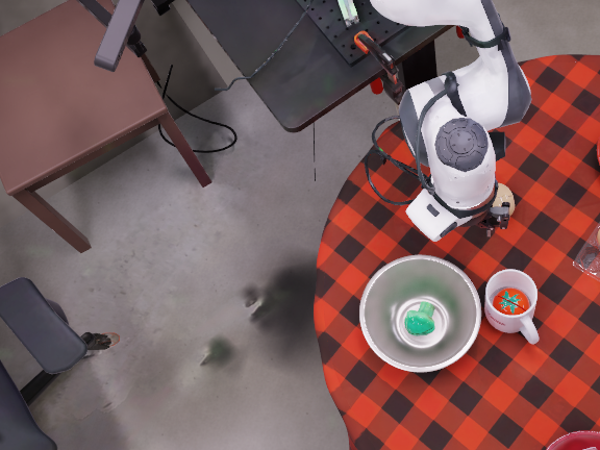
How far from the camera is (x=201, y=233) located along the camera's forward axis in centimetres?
252.7

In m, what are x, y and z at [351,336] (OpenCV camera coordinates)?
(0.090, 0.195, 1.590)

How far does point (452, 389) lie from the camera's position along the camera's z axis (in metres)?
1.53

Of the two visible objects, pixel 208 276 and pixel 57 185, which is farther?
pixel 57 185

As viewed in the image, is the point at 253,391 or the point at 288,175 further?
the point at 288,175

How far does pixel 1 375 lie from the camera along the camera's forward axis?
1963mm

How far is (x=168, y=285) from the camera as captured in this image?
248.8 centimetres

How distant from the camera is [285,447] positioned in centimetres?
227.6

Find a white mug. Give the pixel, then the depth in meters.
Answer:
[526, 318], 1.462 meters

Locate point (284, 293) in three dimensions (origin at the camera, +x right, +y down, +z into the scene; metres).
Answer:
(-0.040, 0.181, 2.422)

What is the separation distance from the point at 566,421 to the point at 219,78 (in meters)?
1.58

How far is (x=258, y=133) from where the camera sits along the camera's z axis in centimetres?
260.9

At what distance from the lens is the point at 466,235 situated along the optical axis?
162.0 centimetres

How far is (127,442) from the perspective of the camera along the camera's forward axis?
235.0 cm

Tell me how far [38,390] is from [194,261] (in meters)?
0.53

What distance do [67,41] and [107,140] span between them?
313mm

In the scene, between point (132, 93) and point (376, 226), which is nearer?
point (376, 226)

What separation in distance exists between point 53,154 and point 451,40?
1169 mm
